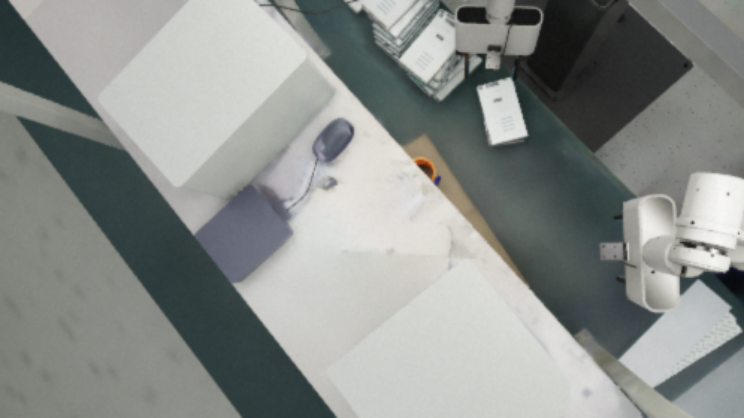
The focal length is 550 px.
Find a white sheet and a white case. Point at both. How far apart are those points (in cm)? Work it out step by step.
White sheet: at (671, 336), depth: about 130.2 cm
White case: at (441, 382), depth: about 78.7 cm
Offset across the image: about 61.5 cm
Depth offset = 130.2 - 78.7 = 51.5 cm
Distance = sqrt(offset across the image^2 + depth offset^2) = sqrt(61.5^2 + 51.5^2) = 80.2 cm
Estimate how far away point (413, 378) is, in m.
0.794
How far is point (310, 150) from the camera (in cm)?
106.0
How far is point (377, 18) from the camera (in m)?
1.288
